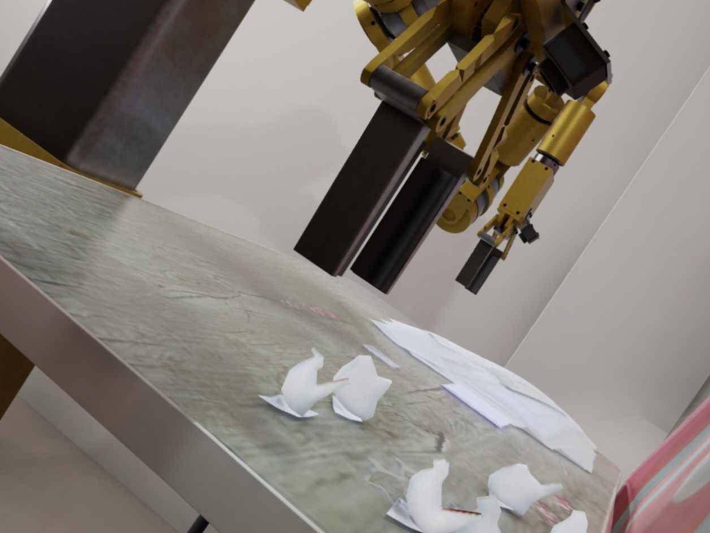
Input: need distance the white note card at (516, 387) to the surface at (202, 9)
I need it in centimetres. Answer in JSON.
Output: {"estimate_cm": 68.9}
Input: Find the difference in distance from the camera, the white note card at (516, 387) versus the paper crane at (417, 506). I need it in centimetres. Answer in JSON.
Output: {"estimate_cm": 77.0}
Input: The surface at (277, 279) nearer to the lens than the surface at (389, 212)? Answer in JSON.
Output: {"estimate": false}
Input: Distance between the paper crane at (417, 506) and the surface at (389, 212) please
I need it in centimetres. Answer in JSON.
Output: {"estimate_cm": 16.3}
